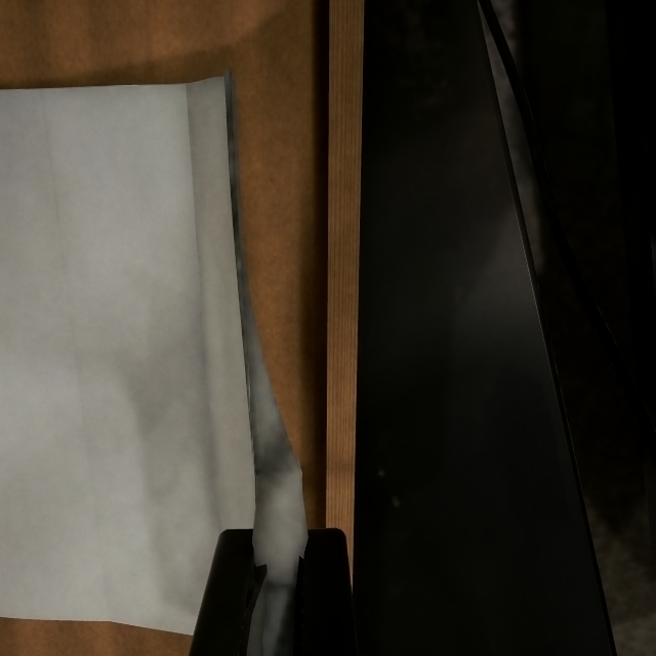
Query: what is distance of the wooden tray wall seen at (347, 30) to the camera
Use millimetres. Leave out the unit.
Result: 163
Query: Depth of the spot at (429, 264) from the viewer (millimetres)? Leave out the unit.
Result: 207
Query: Distance, the spot at (304, 614) to the wooden tray wall seen at (347, 30) (millimetres)? Leave out the unit.
Result: 129
